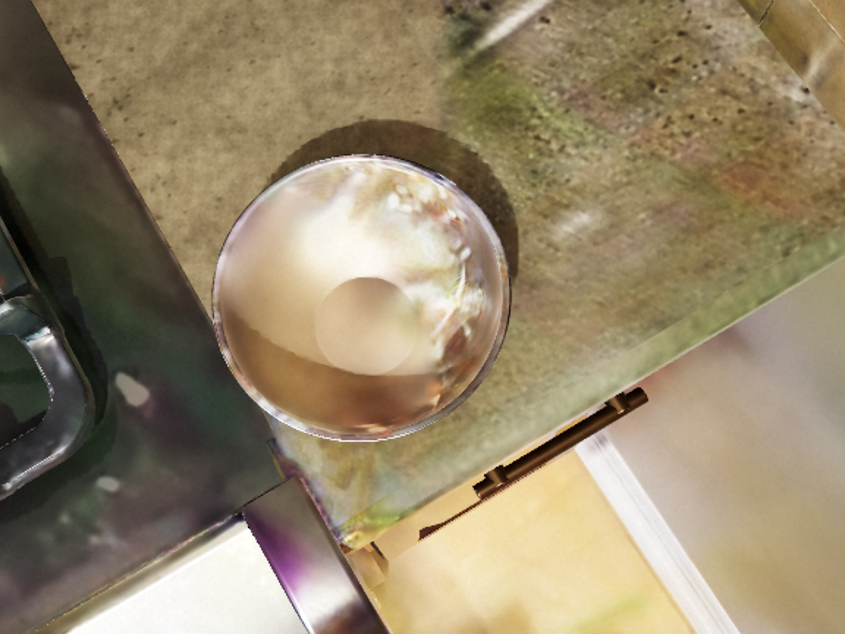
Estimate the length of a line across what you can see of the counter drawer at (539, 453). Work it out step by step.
True span ≈ 11.0 cm
Edges: (475, 492), (643, 391)
Span in the image = √((643 − 475)² + (492 − 391)²) = 196 px
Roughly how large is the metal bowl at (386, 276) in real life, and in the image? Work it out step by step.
True span ≈ 12.6 cm
Edges: (211, 298), (511, 298)
Span in the image = 511 − 211 = 300 px
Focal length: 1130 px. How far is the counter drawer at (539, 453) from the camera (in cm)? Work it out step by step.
Distance from the camera = focal length × true span / span in the image = 1130 × 11.0 / 196 = 63.4 cm
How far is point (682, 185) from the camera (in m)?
0.528
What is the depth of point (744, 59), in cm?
54.0
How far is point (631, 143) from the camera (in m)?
0.536
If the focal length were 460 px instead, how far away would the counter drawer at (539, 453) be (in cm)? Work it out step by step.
Distance from the camera = focal length × true span / span in the image = 460 × 11.0 / 196 = 25.8 cm
